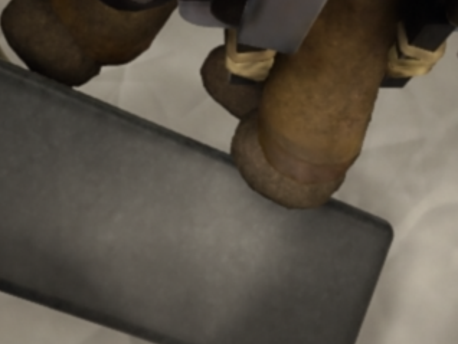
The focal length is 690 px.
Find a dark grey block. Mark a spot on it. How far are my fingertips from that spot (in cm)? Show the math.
Where the fingertips would meet: at (316, 48), depth ≈ 17.1 cm
Dark grey block: at (206, 284), depth ≈ 17.0 cm
Ahead = object depth - fingertip depth = 17.0 - 17.1 = -0.1 cm
Right of the fingertips ≈ -2.7 cm
Down from the fingertips ≈ 5.8 cm
Total distance = √(ahead² + right² + down²) = √((-0.1)² + (-2.7)² + 5.8²) = 6.4 cm
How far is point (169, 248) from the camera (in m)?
0.168
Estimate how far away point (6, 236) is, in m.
0.158
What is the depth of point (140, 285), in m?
0.166
